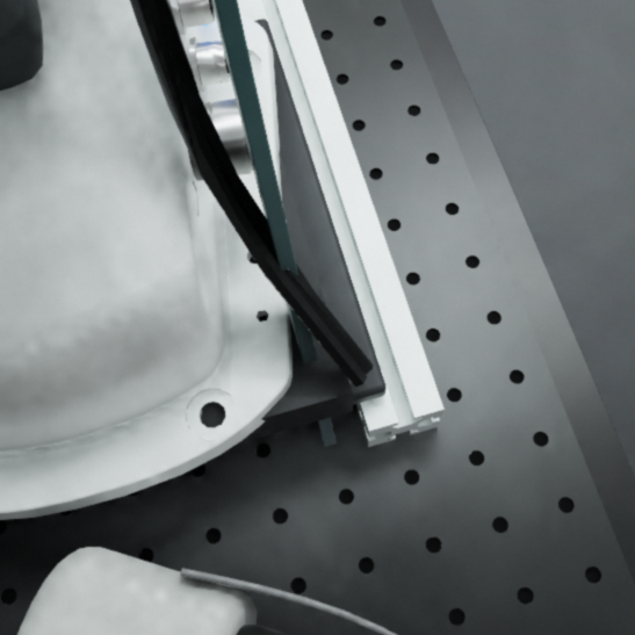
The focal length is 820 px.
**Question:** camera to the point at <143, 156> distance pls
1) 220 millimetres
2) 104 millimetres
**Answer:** 1

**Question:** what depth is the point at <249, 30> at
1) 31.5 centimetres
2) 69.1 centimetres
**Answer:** 1

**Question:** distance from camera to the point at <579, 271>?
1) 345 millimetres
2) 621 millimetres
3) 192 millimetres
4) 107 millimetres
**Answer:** 1

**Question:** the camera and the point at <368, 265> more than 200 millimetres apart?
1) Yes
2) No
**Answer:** 1

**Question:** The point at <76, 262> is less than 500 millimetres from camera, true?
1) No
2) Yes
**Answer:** 2

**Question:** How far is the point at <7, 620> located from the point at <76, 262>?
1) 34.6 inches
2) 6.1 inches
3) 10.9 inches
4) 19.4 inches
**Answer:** 2

